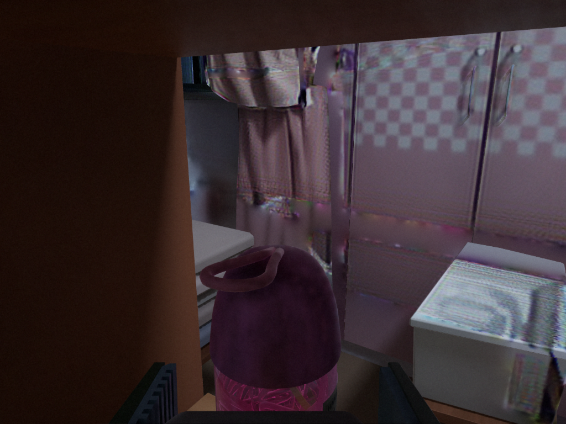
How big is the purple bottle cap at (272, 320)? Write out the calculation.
Actual size ≈ 3.5 cm
Endpoints: (262, 245), (281, 388)
Size in the image = √((281 - 262)² + (388 - 245)²) = 144 px
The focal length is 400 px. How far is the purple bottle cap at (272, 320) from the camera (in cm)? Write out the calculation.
Distance from the camera = focal length × actual size / size in the image = 400 × 3.5 / 144 = 9.7 cm
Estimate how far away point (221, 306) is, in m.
0.102
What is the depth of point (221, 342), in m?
0.101
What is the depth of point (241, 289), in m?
0.077
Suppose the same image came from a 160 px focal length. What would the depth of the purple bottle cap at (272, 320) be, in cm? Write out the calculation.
Distance from the camera = focal length × actual size / size in the image = 160 × 3.5 / 144 = 3.9 cm
